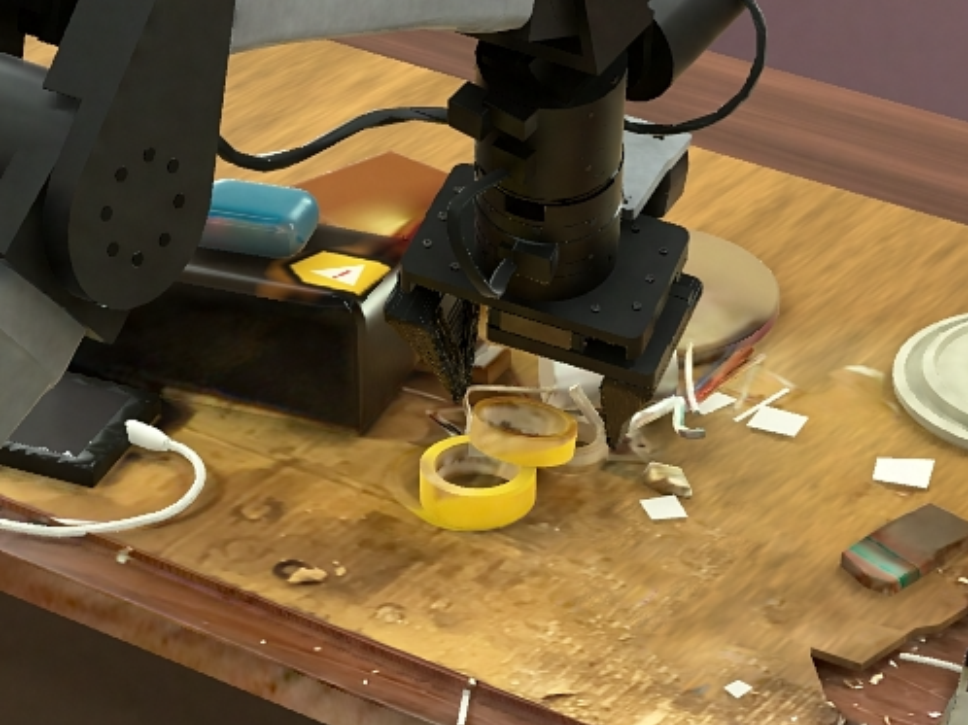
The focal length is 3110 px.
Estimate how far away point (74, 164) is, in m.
0.89
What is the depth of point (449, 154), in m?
1.61
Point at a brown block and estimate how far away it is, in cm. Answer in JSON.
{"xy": [883, 570], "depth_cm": 127.0}
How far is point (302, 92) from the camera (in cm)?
166.7
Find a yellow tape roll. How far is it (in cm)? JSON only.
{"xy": [498, 418], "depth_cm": 134.1}
